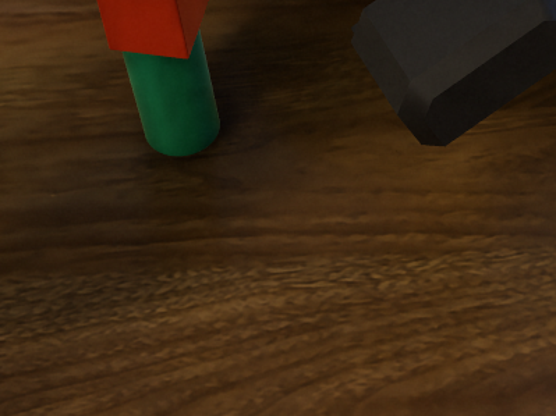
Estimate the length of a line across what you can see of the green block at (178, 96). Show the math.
True span ≈ 2.8 cm
Endpoints: (138, 108), (212, 87)
Span in the image = √((212 - 138)² + (108 - 87)²) = 77 px
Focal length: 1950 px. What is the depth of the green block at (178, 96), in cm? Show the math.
Distance = focal length · true span / span in the image = 1950 · 2.8 / 77 = 70.9 cm
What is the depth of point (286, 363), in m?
0.663
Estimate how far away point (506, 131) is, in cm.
72.7
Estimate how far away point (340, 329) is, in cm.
67.1
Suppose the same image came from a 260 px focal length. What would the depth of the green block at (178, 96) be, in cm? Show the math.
Distance = focal length · true span / span in the image = 260 · 2.8 / 77 = 9.5 cm
